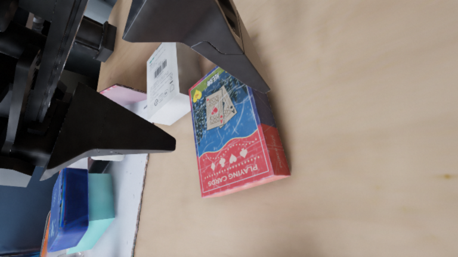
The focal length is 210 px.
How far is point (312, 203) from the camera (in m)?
0.106
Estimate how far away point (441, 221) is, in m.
0.075
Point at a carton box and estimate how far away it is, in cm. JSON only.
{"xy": [103, 203], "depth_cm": 27.6}
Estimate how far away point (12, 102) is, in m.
0.077
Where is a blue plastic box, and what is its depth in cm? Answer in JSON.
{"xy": [74, 191], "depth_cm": 26.2}
